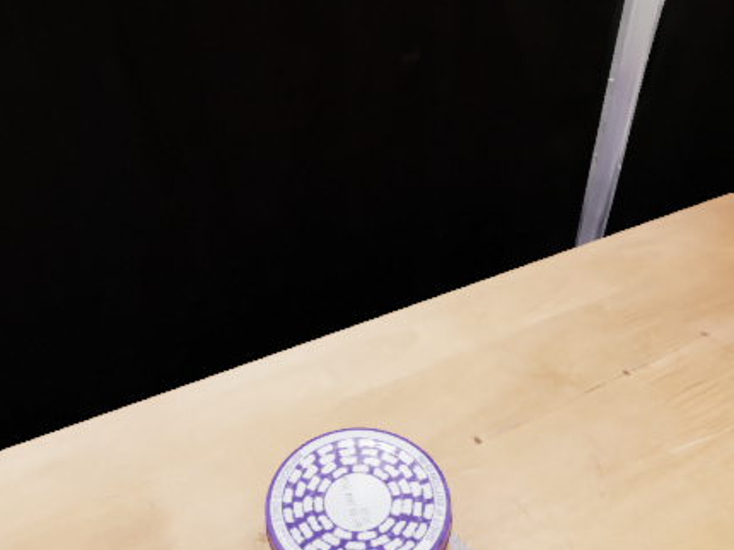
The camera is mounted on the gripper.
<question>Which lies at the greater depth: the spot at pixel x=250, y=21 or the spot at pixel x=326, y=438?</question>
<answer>the spot at pixel x=250, y=21</answer>
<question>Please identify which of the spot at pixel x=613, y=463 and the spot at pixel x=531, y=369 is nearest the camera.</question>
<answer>the spot at pixel x=613, y=463</answer>
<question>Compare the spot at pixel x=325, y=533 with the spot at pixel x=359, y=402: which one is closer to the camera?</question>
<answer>the spot at pixel x=325, y=533</answer>
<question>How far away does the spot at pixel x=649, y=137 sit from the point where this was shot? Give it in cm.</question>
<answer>75.0 cm</answer>
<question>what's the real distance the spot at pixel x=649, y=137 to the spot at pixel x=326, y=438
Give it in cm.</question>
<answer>67.8 cm</answer>
